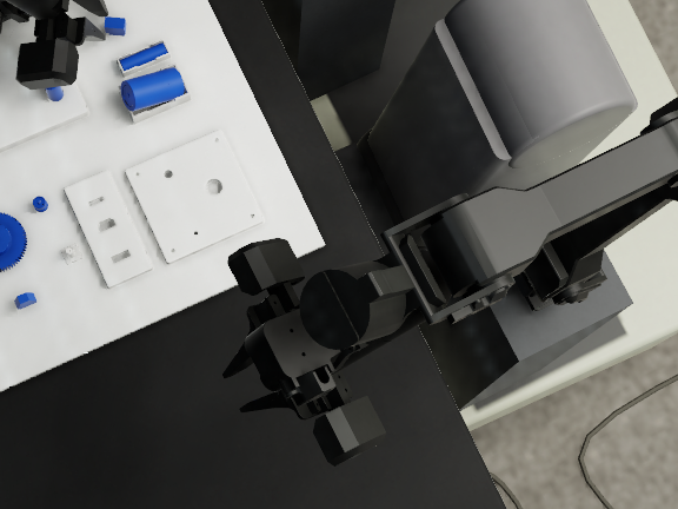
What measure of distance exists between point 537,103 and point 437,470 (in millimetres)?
408

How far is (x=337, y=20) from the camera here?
179.5 cm

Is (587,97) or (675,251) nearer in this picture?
(587,97)

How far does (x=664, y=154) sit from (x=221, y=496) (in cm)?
60.3

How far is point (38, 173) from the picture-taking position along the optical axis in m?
1.48

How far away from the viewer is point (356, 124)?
2.06 metres

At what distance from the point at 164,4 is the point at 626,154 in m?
0.65

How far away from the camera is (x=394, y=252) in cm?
102.4

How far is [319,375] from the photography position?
3.508 feet

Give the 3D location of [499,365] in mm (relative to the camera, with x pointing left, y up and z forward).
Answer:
(-179, -124, 1567)

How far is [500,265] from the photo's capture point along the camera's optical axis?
1.01 metres

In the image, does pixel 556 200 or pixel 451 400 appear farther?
pixel 451 400

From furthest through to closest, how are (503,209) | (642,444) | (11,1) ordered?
(642,444) > (11,1) > (503,209)

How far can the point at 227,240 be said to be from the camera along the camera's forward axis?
1.48m

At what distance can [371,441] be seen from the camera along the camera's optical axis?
1.10 metres

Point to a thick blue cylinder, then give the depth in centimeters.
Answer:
(157,91), 146.5 centimeters

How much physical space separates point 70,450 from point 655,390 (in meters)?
1.17

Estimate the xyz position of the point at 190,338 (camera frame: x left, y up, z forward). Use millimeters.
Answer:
(154, -87, 1457)
